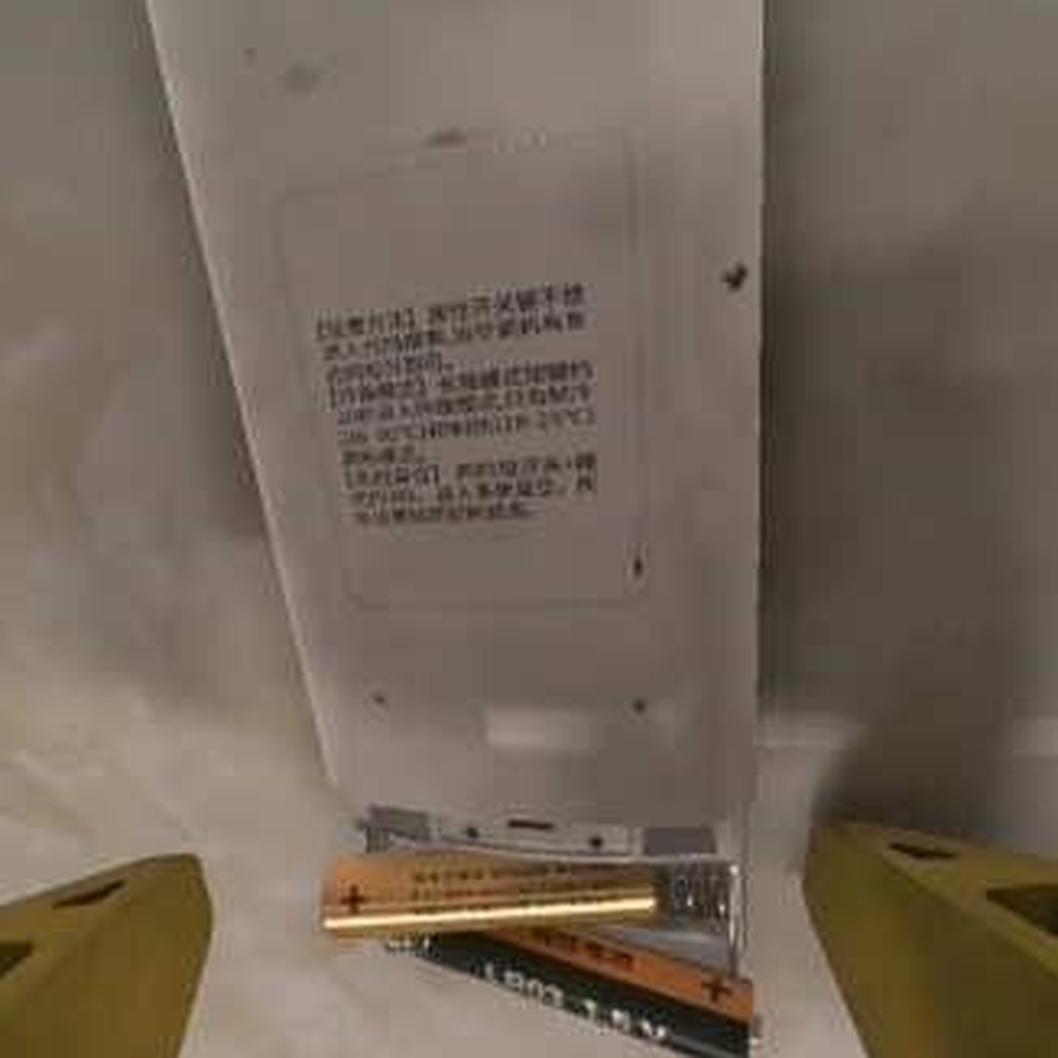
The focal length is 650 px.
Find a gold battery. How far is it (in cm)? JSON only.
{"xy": [615, 890], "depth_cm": 8.1}
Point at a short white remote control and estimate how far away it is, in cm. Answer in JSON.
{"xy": [504, 124], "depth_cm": 5.2}
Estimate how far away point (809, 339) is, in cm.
6.8
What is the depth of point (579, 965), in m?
0.084
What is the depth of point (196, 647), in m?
0.103
